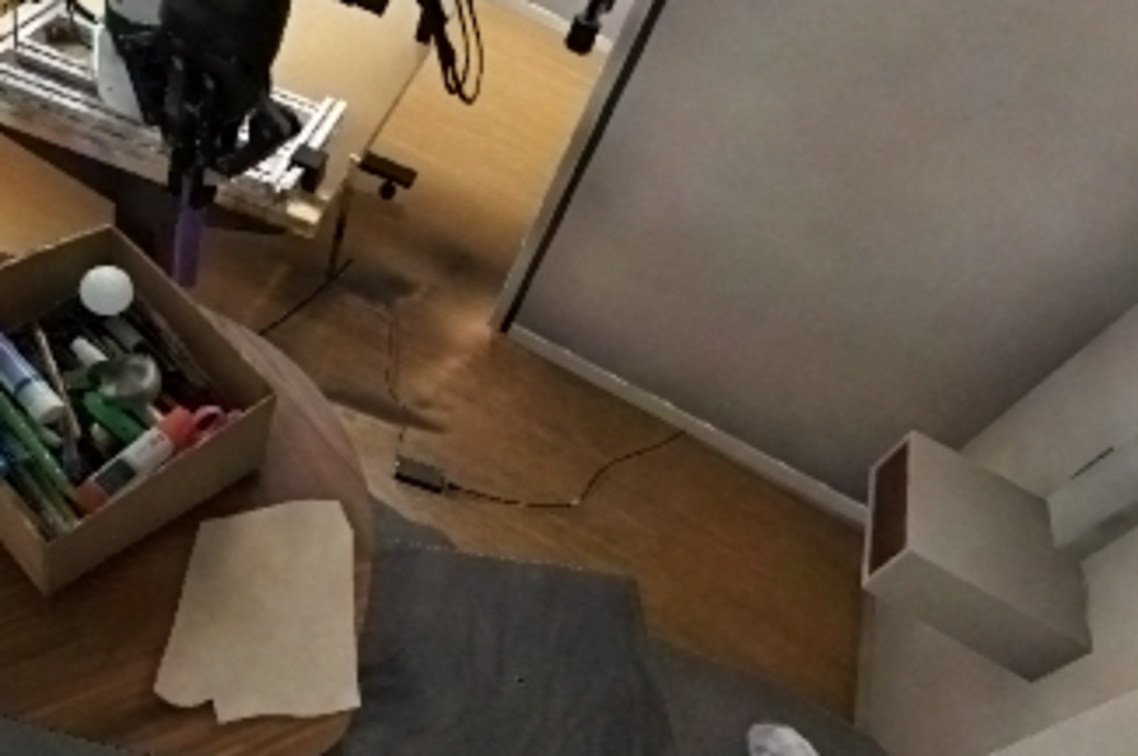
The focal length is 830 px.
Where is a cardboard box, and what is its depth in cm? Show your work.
Position in the image: (29, 295)
Edge pixels: (4, 262), (163, 524)
Apparent span = √((163 − 4)² + (524 − 262)²) = 306 px
Physical span ≈ 25.1 cm
Distance = focal length × physical span ÷ apparent span = 830 × 25.1 ÷ 306 = 68.1 cm
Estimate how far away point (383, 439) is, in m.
1.942
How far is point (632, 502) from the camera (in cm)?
204.3
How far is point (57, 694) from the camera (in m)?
0.582
